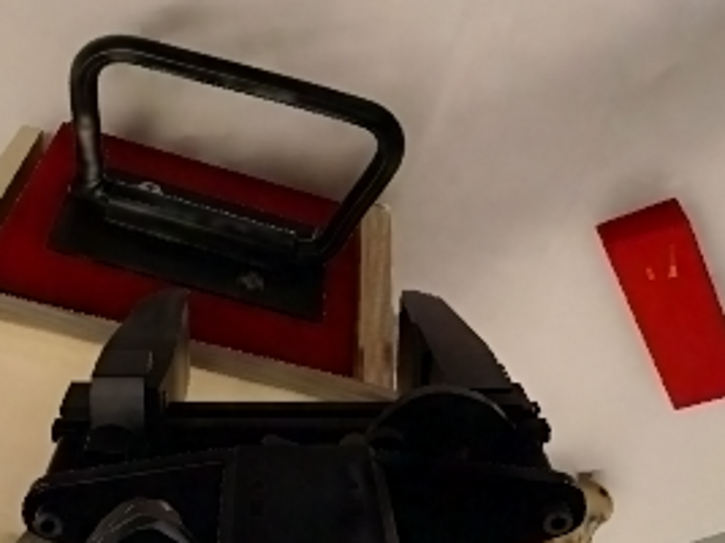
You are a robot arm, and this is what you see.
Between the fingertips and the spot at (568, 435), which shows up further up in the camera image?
The fingertips
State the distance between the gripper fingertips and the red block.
17.1 cm
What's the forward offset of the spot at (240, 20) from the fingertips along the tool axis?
8.8 cm
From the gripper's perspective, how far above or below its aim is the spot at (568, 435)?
Down by 11.9 cm
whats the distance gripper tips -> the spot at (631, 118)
14.8 cm
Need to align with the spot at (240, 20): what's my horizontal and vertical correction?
Left by 1.6 cm, up by 6.7 cm
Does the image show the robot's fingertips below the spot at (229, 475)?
No
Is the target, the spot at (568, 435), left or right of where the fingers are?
Right
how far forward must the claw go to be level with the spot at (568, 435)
12.6 cm
